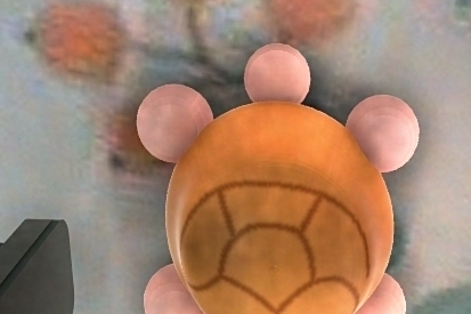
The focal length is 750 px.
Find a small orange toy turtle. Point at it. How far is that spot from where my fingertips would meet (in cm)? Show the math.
Where the fingertips would meet: pixel (285, 257), depth ≈ 15.6 cm
Small orange toy turtle: pixel (270, 231), depth ≈ 13.7 cm
Forward = object depth - fingertip depth = 13.7 - 15.6 = -1.9 cm
Right of the fingertips ≈ -0.2 cm
Down from the fingertips ≈ -0.6 cm
Total distance = √(forward² + right² + down²) = √((-1.9)² + (-0.2)² + (-0.6)²) = 2.0 cm
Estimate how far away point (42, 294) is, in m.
0.133
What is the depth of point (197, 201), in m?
0.140
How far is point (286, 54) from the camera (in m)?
0.148
